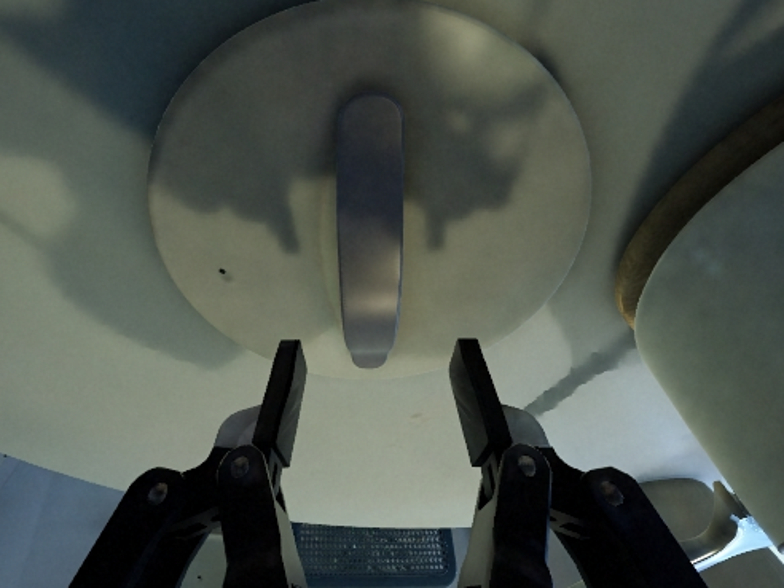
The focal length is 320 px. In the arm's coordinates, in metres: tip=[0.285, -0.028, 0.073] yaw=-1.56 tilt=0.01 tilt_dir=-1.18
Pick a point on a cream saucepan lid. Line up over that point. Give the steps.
Cream saucepan lid: pixel (408, 201)
Going straight down, the gripper lands at: (375, 316)
Gap right in the picture ≈ 0.013 m
Gap up in the picture ≈ 0.039 m
Picture right, in the arm's axes = (cos(yaw), sin(yaw)) = (cos(-1.56), sin(-1.56)) = (0.011, -1.000)
Picture up, in the arm's axes = (-sin(yaw), cos(yaw)) = (1.000, 0.011)
Move = gap right × picture right + gap up × picture up = 0.013 × (0.011, -1.000) + 0.039 × (1.000, 0.011) = (0.039, -0.013) m
Target = tip + move = (0.285, -0.028) + (0.039, -0.013) = (0.324, -0.041) m
Distance to move = √(0.039² + (-0.013)²) = 0.041 m
Already lined up (within 0.02 m)? 0.041 ≥ 0.02, so no
